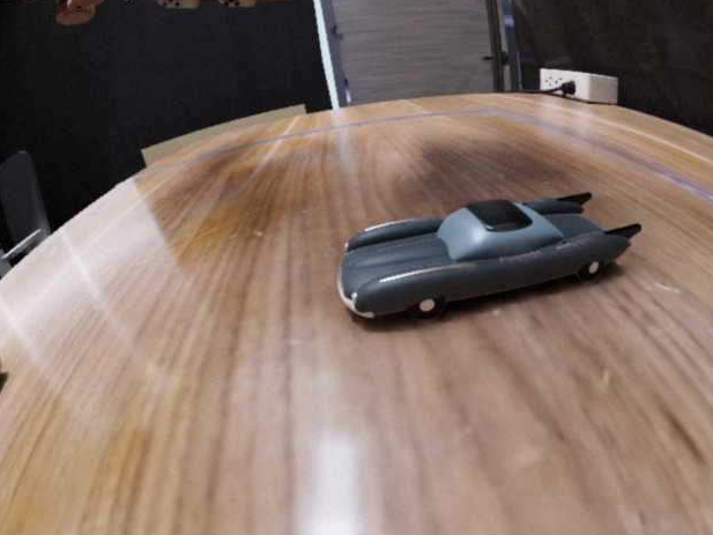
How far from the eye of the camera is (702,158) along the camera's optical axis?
15.9cm

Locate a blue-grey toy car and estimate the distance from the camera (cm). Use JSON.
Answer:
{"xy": [543, 228], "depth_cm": 7.5}

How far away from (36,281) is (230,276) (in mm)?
153

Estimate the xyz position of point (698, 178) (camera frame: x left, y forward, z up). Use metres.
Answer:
(-0.210, 0.128, 0.054)

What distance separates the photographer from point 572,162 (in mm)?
161

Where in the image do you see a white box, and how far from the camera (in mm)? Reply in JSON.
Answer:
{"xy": [579, 88], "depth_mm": 396}

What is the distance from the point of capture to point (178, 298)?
10.1 centimetres

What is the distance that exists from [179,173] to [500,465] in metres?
0.34

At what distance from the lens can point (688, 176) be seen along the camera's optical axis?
0.13 metres

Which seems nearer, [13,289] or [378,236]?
[378,236]

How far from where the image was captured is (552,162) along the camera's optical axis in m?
0.16

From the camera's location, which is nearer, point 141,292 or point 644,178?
point 141,292

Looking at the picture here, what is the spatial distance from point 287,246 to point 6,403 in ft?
0.39

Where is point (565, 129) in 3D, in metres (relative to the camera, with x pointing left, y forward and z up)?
(-0.177, 0.234, 0.115)

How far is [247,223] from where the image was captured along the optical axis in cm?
14.5

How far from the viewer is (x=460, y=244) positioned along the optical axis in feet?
0.25

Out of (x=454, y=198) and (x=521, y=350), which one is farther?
(x=454, y=198)

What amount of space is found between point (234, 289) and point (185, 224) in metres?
0.08

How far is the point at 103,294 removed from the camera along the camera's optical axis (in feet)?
0.37
